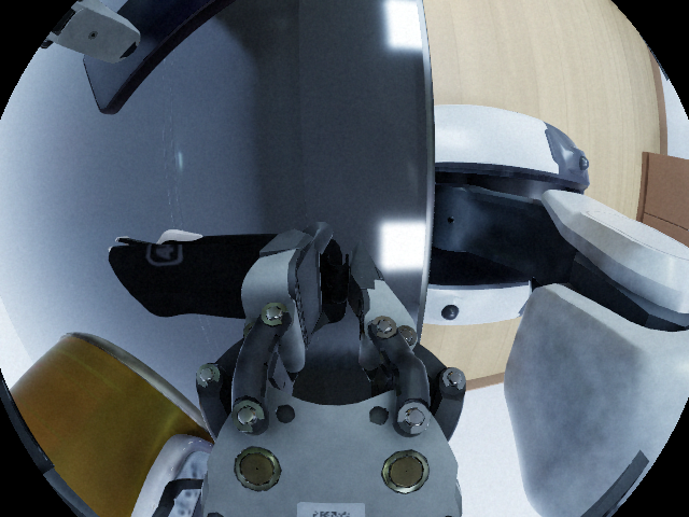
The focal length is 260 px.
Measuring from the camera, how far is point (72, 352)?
0.420ft

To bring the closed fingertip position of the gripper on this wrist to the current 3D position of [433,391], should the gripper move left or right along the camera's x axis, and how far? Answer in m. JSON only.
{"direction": "right", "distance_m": 0.033}

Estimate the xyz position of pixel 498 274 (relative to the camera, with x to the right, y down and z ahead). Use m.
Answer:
(0.426, 0.043, 0.617)

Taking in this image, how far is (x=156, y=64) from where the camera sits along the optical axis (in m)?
0.101

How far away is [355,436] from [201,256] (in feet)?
0.402

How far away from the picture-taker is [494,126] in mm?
460

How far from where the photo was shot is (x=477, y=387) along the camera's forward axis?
1161 mm

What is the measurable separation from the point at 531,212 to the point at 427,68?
19.52 inches

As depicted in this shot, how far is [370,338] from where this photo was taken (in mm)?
84

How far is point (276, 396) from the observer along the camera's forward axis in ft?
0.210

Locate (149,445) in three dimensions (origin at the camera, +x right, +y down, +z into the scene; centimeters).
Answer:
(-15.5, 14.9, 12.2)

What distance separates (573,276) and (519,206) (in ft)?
1.270

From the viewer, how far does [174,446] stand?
0.136 metres

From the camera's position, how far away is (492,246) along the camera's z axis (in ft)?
1.902

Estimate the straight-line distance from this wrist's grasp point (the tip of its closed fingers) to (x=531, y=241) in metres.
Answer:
0.556

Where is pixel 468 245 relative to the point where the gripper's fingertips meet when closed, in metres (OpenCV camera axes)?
(0.334, -0.033, 0.495)

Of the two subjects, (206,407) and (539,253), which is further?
(539,253)

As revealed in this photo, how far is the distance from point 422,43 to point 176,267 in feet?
0.649

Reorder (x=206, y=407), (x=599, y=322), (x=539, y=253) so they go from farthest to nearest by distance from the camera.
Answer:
(x=539, y=253) → (x=599, y=322) → (x=206, y=407)

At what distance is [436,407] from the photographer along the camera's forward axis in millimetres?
69

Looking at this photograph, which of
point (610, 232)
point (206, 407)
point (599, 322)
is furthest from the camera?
point (610, 232)

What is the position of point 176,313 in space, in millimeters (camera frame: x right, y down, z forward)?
(-125, 41, 158)

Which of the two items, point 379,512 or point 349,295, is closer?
point 379,512

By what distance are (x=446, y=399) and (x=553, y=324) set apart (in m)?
0.136

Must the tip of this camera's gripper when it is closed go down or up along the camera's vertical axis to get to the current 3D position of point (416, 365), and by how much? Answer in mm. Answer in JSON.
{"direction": "down", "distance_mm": 33}

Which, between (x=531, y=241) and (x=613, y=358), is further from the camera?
(x=531, y=241)
